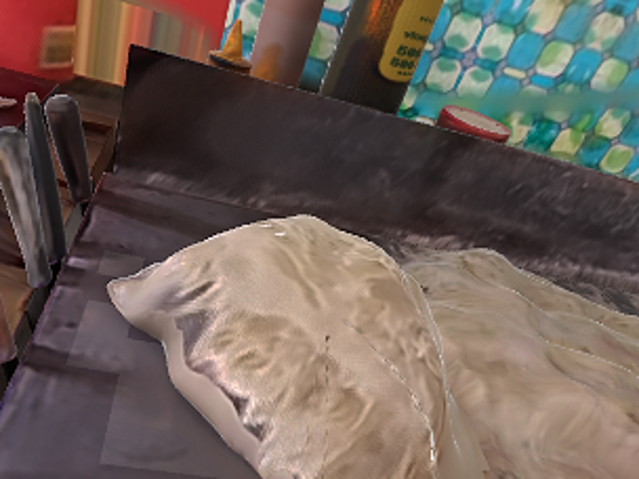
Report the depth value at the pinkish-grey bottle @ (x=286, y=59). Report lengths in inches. about 22.6 inches
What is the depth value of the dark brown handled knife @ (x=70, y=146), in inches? about 16.3 inches
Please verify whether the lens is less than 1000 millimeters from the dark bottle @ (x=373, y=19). yes
